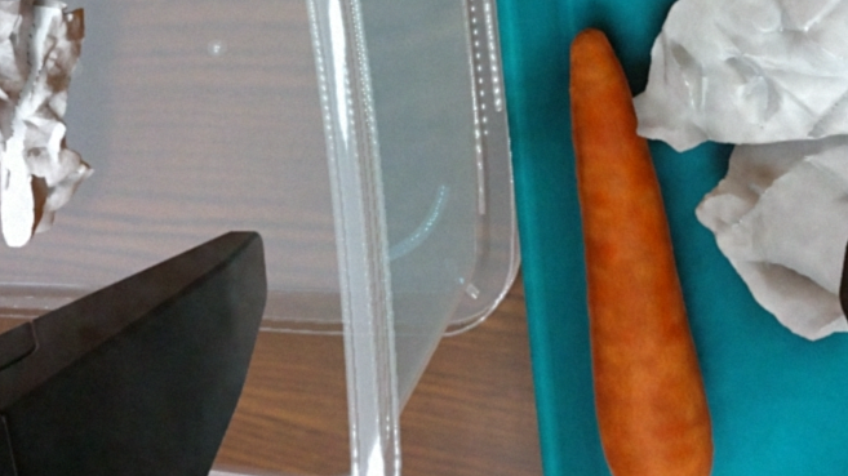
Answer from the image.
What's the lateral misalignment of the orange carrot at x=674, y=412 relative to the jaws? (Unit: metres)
Right: 0.039 metres.
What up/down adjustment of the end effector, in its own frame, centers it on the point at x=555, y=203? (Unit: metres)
Down: 0.039 metres.
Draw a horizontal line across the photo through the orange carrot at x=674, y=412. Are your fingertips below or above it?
Above.
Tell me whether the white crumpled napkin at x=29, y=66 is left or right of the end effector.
Left.
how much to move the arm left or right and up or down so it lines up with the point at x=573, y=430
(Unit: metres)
Right: 0.018 metres, then down: 0.104 metres.
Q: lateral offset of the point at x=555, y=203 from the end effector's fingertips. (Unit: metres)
Right: 0.011 metres.
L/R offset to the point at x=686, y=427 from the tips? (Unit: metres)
Right: 0.043 metres.
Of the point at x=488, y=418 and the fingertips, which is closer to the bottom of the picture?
The point at x=488, y=418.
